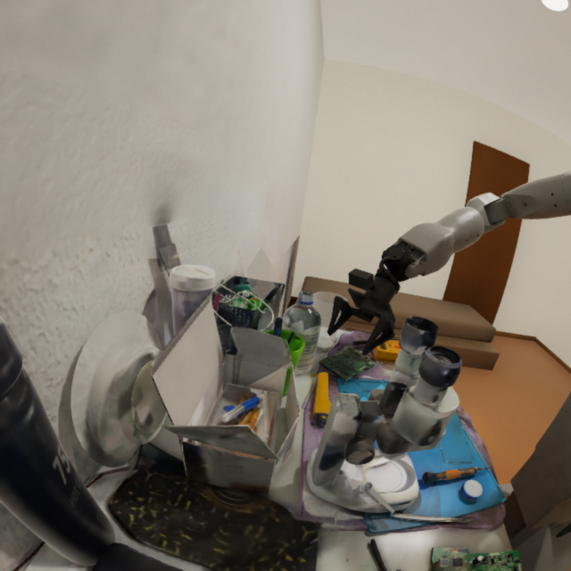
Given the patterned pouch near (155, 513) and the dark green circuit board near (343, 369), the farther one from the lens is the dark green circuit board.
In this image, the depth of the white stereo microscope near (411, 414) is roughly 21.3 cm.
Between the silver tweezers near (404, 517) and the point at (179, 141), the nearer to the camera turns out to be the silver tweezers near (404, 517).
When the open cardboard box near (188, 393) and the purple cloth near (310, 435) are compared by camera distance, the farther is the purple cloth.
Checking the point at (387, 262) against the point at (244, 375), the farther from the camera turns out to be the point at (387, 262).
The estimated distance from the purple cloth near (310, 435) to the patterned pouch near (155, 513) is 24.9 cm.
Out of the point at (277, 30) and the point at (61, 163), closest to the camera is the point at (61, 163).
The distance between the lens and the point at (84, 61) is 14.8 cm.
